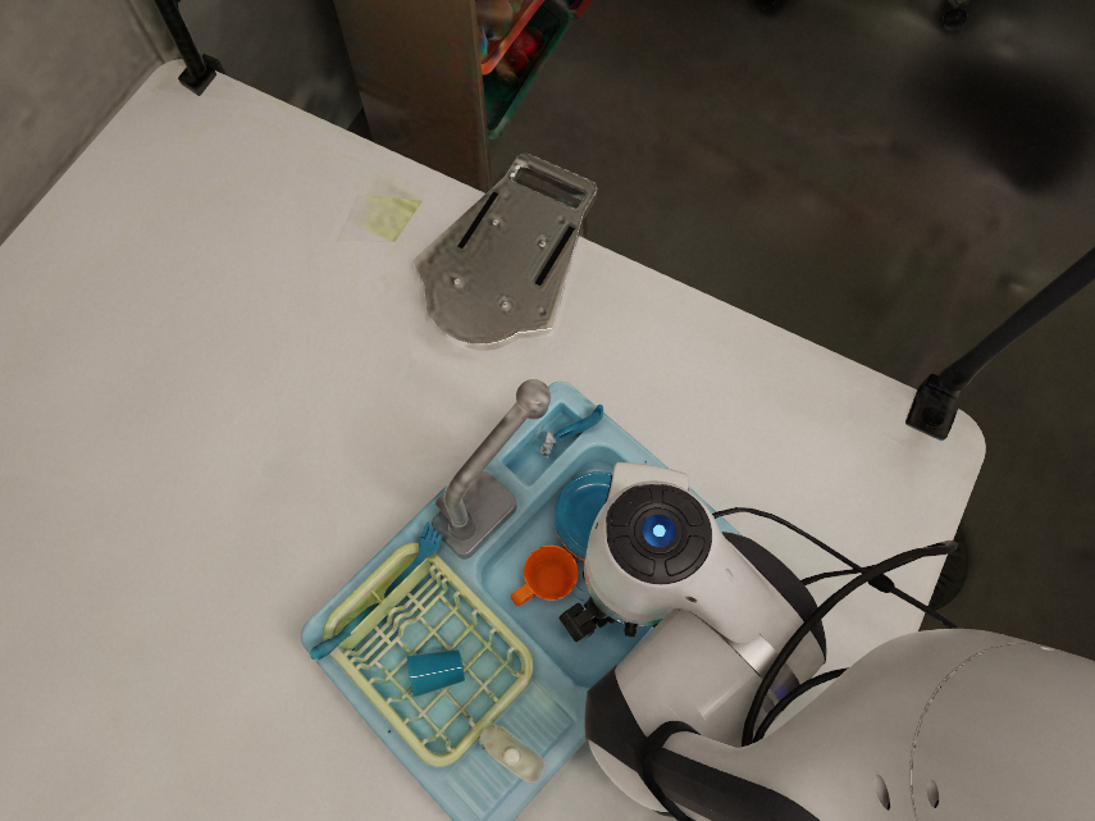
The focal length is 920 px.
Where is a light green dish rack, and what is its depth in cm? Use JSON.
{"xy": [356, 601], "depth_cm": 92.1}
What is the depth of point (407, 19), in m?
1.589
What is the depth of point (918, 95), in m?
2.119
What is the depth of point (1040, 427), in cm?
178.4
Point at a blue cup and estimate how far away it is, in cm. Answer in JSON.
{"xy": [432, 665], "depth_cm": 91.1}
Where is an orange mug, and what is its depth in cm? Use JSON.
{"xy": [544, 568], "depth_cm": 98.1}
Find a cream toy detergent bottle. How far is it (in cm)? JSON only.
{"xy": [524, 765], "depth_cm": 78.3}
